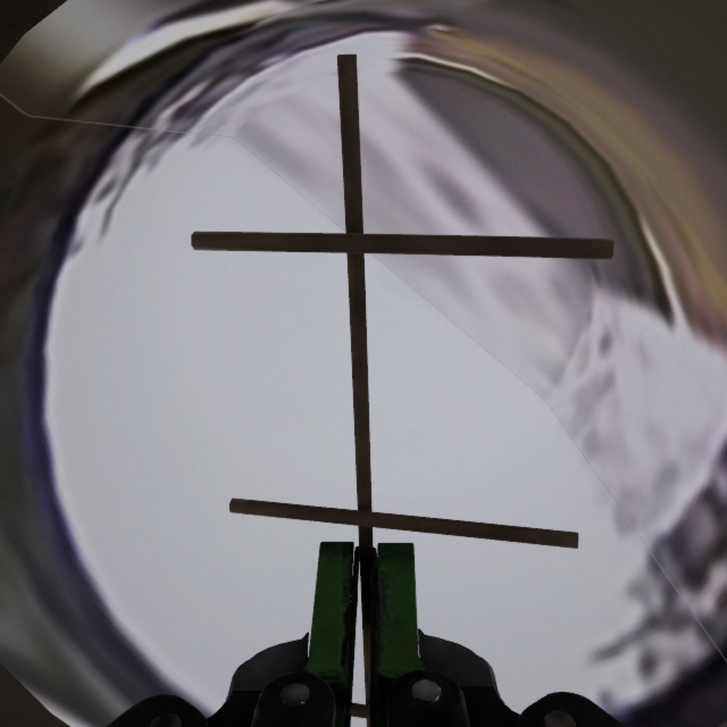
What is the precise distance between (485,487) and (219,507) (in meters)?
0.156

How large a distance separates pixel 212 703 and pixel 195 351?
21.1 centimetres

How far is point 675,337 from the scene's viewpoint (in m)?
0.332

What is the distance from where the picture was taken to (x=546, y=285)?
1.400 feet

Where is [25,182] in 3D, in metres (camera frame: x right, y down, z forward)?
(-0.102, -0.055, 0.218)

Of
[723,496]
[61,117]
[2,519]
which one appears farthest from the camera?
[723,496]

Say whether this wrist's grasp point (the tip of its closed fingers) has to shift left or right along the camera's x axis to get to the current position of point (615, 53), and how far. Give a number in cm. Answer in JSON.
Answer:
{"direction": "right", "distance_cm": 7.9}

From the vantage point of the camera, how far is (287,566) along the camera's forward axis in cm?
37.8

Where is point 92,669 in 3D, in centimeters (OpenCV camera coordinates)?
(-9.9, 11.2, 26.6)

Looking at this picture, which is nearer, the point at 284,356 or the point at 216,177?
the point at 216,177

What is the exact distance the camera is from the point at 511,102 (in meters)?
0.366

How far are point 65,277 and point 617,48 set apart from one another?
0.707 feet

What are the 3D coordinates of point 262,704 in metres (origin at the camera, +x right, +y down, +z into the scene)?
(-0.015, 0.051, 0.108)

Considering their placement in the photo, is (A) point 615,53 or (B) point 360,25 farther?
(B) point 360,25

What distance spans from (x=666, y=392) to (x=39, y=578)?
0.912ft

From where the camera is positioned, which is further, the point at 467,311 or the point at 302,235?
the point at 467,311

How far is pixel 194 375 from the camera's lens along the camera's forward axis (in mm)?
436

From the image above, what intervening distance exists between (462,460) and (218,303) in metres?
0.182

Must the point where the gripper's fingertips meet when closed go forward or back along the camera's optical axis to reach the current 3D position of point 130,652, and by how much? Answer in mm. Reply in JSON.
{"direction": "forward", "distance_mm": 128}

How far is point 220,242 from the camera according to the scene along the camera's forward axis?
0.397ft

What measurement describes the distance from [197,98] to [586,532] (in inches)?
10.41

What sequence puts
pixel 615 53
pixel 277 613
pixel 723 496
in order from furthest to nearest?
pixel 277 613 → pixel 723 496 → pixel 615 53

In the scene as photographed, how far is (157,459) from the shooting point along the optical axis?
0.365 m

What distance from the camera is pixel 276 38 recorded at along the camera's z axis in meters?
0.259

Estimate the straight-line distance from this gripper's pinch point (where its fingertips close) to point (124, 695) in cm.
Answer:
16.3

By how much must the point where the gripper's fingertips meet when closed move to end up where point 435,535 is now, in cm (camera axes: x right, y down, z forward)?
(4.0, 4.9, 25.7)

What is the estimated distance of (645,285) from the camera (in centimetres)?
35.3
